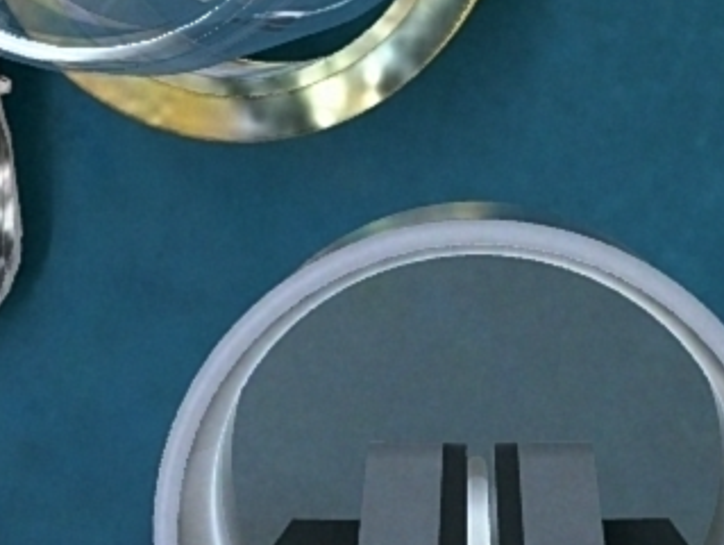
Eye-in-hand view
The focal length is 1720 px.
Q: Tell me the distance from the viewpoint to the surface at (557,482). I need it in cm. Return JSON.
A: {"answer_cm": 11.1}
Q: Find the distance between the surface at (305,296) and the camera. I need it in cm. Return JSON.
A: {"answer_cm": 13.0}
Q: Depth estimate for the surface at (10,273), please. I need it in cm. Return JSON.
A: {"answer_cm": 39.1}
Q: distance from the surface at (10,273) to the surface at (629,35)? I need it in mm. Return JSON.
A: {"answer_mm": 148}
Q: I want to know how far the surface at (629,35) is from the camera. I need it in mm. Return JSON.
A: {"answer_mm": 380}
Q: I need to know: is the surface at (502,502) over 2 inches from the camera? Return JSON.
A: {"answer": true}
